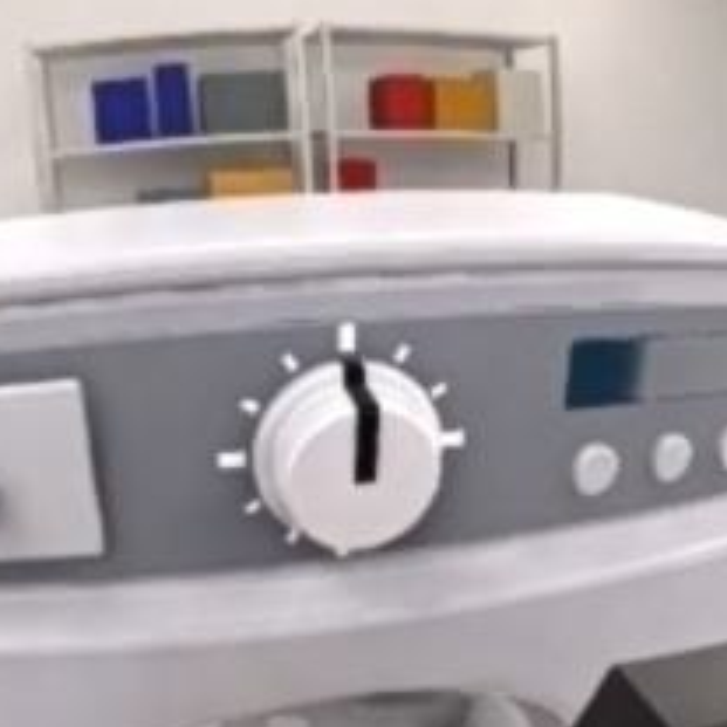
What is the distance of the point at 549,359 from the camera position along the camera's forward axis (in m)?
0.180

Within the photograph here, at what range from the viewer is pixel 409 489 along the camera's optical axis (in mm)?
159

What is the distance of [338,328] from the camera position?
0.161 m

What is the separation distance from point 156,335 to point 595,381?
0.389ft

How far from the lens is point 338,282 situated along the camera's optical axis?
0.162 m

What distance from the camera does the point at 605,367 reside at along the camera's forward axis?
18.5 cm

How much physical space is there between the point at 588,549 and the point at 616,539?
1.2 cm

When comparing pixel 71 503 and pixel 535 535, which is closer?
pixel 71 503

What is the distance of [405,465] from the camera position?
0.156 meters

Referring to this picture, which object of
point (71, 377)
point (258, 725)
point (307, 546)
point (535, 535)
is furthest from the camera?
point (258, 725)

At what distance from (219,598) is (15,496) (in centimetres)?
6.1

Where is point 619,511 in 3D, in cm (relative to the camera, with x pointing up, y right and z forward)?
(-4.4, 8.4, 20.6)

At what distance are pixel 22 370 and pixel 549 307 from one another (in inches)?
5.23

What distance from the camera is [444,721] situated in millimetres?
348

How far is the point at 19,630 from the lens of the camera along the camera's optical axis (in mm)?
153

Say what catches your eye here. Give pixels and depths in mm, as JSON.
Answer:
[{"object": "washing machine dial", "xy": [321, 461], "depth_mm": 150}]

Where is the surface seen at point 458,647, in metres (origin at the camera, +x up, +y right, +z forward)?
(-0.081, 0.031, 0.186)

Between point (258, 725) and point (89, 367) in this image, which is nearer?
point (89, 367)
